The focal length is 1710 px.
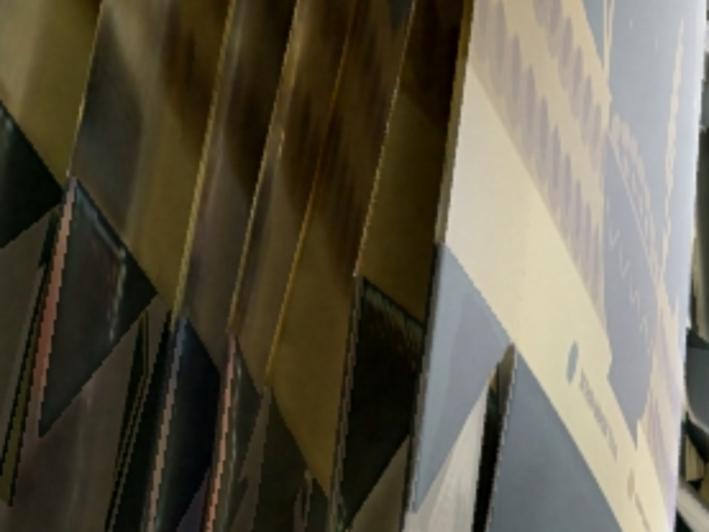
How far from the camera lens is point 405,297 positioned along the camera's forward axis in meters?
0.15

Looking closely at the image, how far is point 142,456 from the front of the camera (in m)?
0.15

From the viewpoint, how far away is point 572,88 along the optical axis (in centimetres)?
17.6

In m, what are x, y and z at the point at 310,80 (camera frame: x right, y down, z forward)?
(-0.004, -0.017, 0.156)

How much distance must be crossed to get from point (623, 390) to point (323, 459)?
51mm

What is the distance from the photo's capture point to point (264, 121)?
16.2 cm

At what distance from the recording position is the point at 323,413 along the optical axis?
0.17 meters

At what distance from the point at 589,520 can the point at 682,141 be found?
96 mm

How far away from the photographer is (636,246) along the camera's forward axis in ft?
0.70

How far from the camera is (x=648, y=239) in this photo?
8.87 inches

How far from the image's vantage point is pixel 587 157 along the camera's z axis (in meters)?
0.18

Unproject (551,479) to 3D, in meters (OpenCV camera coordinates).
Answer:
(0.019, 0.021, 0.167)

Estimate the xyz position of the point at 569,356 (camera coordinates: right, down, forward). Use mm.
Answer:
(22, 9, 174)

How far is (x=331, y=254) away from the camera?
16.1cm
